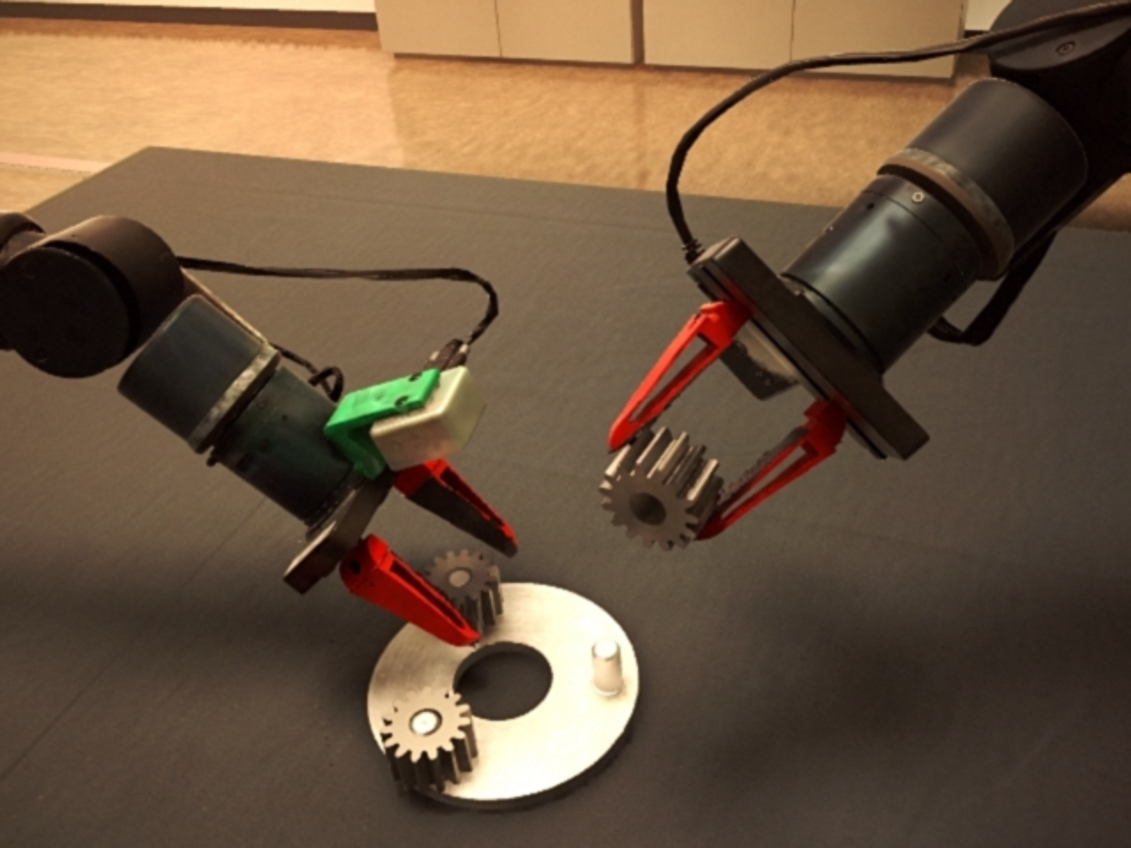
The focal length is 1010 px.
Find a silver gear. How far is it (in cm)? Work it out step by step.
Position in the image: (661, 493)
Opposite edges: (628, 538), (689, 447)
Size in the image = √((689 - 628)² + (538 - 447)²) = 110 px
True size ≈ 4.4 cm
Distance = focal length · true size / size in the image = 1010 · 4.4 / 110 = 40.4 cm
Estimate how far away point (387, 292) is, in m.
0.882
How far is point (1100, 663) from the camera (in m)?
0.506
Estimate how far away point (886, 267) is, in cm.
37.5
